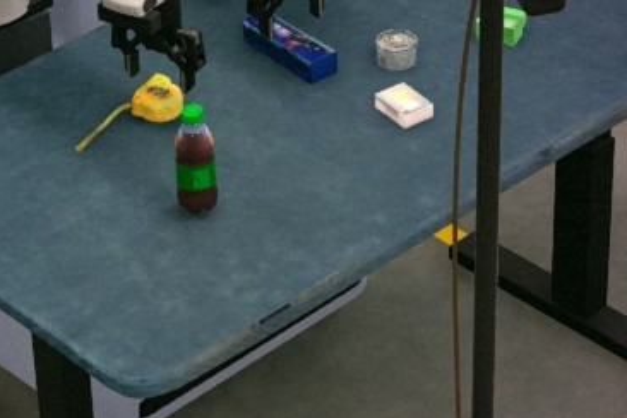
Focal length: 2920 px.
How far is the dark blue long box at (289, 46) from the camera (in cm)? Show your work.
True span ≈ 6.4 cm
Edge pixels: (279, 63), (301, 27)
Span in the image = √((301 - 279)² + (63 - 27)²) = 42 px
Distance = focal length · true span / span in the image = 2920 · 6.4 / 42 = 445.0 cm
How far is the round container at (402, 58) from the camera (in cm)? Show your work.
True span ≈ 5.8 cm
Edge pixels: (377, 60), (416, 58)
Span in the image = √((416 - 377)² + (60 - 58)²) = 39 px
Distance = focal length · true span / span in the image = 2920 · 5.8 / 39 = 434.3 cm
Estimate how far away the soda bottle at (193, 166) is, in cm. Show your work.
True span ≈ 5.6 cm
Edge pixels: (174, 167), (215, 165)
Span in the image = √((215 - 174)² + (167 - 165)²) = 41 px
Distance = focal length · true span / span in the image = 2920 · 5.6 / 41 = 398.8 cm
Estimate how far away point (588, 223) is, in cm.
488.4
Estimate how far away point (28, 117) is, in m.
4.26
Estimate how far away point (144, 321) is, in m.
3.85
